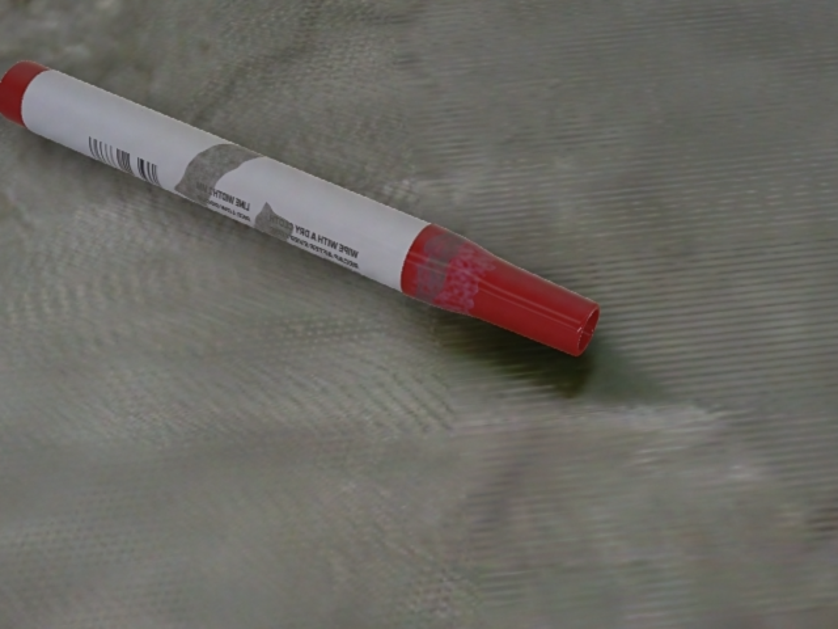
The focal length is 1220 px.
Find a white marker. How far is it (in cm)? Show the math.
Position in the image: (83, 108)
Endpoints: (194, 201), (221, 138)
Apparent size = √((221 − 194)² + (201 − 138)²) = 69 px
Real size ≈ 1.3 cm
Depth = focal length × real size / apparent size = 1220 × 1.3 / 69 = 23.0 cm
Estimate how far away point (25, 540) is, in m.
0.199
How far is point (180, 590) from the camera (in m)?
0.193
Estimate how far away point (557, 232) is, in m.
0.238
